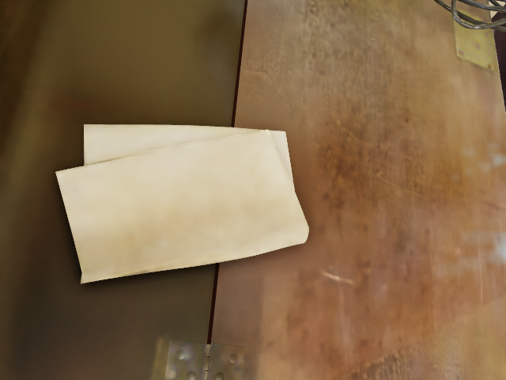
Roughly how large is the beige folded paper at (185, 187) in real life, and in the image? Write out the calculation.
True size ≈ 17.4 cm
Opposite edges: (64, 206), (291, 172)
Size in the image = √((291 − 64)² + (206 − 172)²) = 230 px
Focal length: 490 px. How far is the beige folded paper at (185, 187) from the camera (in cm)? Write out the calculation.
Distance = focal length × true size ÷ size in the image = 490 × 17.4 ÷ 230 = 37.1 cm
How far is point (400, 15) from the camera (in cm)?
55.5
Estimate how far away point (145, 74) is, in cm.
40.7
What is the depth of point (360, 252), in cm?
41.9
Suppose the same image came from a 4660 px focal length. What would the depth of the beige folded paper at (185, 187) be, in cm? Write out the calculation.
Distance = focal length × true size ÷ size in the image = 4660 × 17.4 ÷ 230 = 352.5 cm
